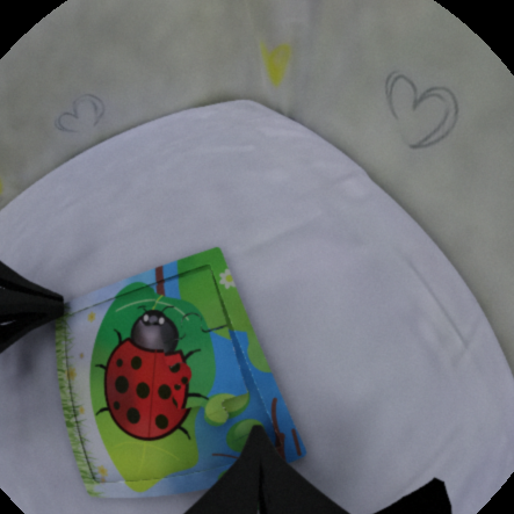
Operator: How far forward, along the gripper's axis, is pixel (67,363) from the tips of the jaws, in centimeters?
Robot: Roughly 2.0 cm ahead of the tips.
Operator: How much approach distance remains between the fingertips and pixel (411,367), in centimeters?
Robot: 2.2 cm in the pointing direction.
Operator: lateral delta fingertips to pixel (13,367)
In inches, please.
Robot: I'd say 8.5 in to the left.
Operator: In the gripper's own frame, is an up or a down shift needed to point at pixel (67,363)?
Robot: Move up.
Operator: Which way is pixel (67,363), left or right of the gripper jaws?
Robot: Pretty sure it's left.
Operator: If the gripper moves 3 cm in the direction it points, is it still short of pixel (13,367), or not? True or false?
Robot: false
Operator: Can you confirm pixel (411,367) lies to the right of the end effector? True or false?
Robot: true
